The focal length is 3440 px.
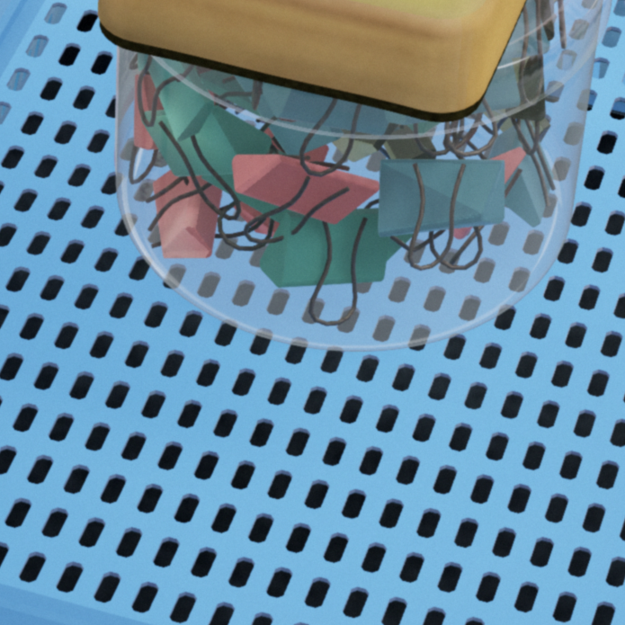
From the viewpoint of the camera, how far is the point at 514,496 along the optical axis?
801mm

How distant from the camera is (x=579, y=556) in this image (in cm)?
78.8

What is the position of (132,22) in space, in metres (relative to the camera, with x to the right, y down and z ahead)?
(-0.032, -0.052, 0.614)

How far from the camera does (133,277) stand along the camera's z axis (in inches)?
33.33

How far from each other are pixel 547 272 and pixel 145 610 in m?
0.129

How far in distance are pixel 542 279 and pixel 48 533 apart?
0.144 m

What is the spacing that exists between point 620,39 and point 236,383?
0.130 m

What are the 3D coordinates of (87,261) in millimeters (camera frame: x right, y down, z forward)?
(-46, -11, 706)

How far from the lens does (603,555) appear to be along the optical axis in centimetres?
65.5

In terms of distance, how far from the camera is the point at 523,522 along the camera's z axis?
2.167 feet

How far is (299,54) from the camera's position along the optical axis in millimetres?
607

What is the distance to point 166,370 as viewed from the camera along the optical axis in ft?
2.704

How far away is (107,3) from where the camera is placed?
61.5 cm

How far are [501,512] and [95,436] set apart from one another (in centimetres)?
17.0

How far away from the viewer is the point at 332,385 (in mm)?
684

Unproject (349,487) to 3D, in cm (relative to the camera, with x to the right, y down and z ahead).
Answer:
(0.7, 3.4, 66.5)
